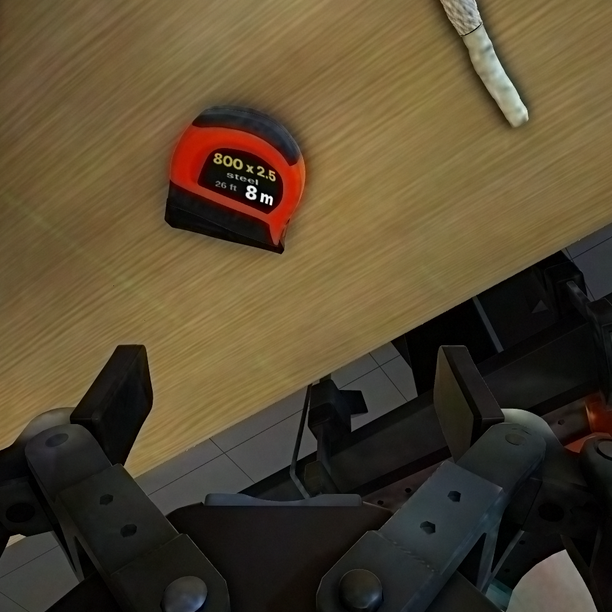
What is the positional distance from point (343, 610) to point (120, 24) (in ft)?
1.144

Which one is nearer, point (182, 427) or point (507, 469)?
point (507, 469)

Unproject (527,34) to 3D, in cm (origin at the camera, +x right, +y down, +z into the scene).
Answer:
(13.0, -15.9, 32.5)

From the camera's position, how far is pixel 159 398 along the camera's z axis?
0.462 metres

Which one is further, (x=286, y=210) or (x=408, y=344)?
(x=408, y=344)

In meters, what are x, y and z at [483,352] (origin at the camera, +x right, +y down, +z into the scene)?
(0.164, 0.042, 0.515)

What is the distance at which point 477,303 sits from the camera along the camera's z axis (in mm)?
629

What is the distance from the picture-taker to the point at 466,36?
31.6 centimetres

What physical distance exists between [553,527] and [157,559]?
0.083 m

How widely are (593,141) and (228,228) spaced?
23.7 centimetres

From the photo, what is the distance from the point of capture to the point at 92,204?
15.20 inches

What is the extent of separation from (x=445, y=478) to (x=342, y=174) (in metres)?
0.290

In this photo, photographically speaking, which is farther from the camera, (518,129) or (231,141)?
(518,129)

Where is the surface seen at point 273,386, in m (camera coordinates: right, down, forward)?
(-0.026, 0.064, 0.451)

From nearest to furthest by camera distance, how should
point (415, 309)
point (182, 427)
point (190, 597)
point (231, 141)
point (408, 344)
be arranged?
point (190, 597) < point (231, 141) < point (415, 309) < point (182, 427) < point (408, 344)

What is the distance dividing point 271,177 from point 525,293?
30.0 cm

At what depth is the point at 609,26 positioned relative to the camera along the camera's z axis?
12.64 inches

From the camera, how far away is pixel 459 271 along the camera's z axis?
0.397 m

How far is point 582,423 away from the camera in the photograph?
1.332 ft

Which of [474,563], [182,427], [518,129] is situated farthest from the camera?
[182,427]

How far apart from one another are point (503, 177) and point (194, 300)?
0.762ft

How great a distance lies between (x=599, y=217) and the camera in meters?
0.374

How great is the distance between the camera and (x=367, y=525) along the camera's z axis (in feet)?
0.331
